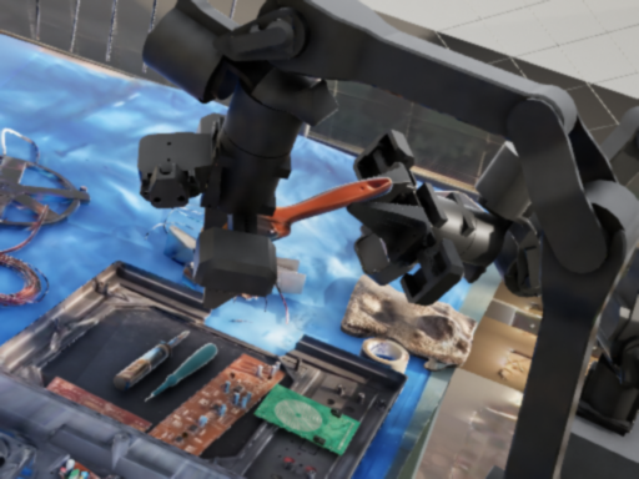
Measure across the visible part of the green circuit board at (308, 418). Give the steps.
Physical size ~ 9.5 cm
Opposite edges: (265, 397), (351, 439)
Apparent size = sqrt((351 - 265)**2 + (439 - 397)**2) = 96 px
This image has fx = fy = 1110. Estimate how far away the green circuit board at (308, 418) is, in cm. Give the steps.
Depth = focal length * physical size / apparent size = 1110 * 9.5 / 96 = 109.8 cm
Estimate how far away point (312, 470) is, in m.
1.044
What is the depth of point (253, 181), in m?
0.860
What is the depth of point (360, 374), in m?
1.221
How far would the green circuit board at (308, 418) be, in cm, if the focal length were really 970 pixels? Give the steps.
Depth = focal length * physical size / apparent size = 970 * 9.5 / 96 = 96.0 cm
